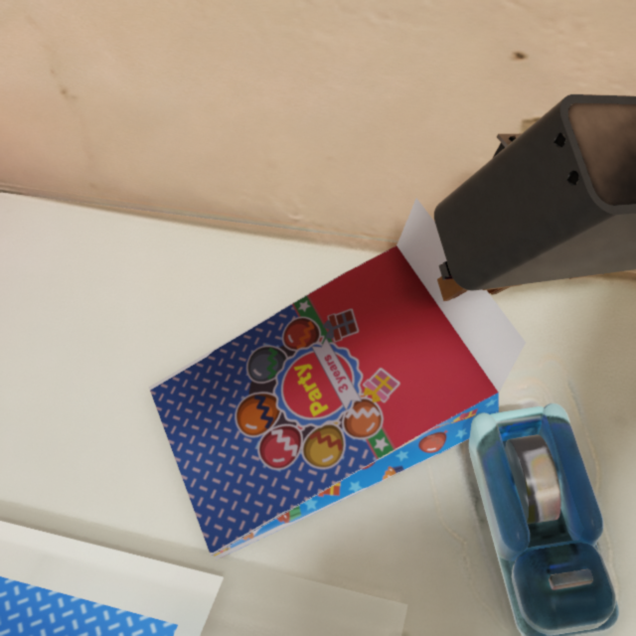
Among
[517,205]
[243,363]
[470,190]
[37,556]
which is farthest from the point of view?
[243,363]

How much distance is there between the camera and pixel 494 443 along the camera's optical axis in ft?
1.37

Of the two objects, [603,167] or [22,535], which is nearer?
[603,167]

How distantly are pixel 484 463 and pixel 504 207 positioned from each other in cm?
16.5

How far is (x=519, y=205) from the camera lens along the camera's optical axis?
0.30 meters

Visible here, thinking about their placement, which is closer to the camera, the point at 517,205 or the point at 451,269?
the point at 517,205

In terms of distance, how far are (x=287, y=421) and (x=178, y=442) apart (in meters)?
0.07

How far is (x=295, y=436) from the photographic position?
0.45 metres

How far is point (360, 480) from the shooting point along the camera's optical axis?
45.7 cm

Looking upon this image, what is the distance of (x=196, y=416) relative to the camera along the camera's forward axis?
481mm

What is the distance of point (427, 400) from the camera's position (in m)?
0.44

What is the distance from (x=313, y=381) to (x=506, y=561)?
150 mm

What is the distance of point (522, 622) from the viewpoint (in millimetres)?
390

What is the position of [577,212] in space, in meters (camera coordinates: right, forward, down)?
(0.094, 0.276, -0.038)

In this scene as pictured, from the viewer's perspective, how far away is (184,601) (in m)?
0.41

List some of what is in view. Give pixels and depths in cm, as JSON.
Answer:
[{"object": "translucent rectangular sheet", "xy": [236, 611], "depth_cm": 40.9}, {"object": "blue tape dispenser", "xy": [541, 445], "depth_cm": 40.5}]

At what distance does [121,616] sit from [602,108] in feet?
1.12

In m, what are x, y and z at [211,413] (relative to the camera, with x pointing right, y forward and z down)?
(-0.067, 0.479, 0.060)
